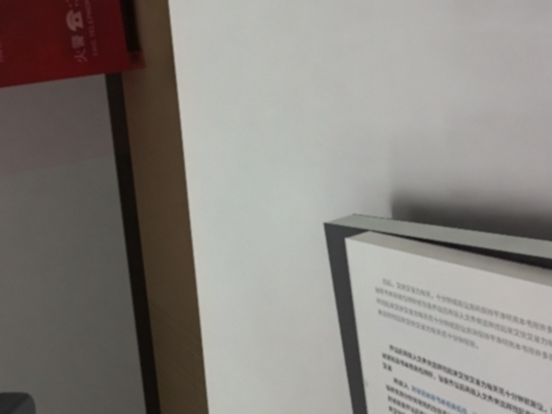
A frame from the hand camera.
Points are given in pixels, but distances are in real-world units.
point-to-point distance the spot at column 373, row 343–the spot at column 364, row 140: 12.2 centimeters
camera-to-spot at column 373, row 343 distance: 40.4 centimeters
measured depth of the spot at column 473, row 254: 34.9 centimeters
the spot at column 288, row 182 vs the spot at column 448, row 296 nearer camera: the spot at column 448, row 296
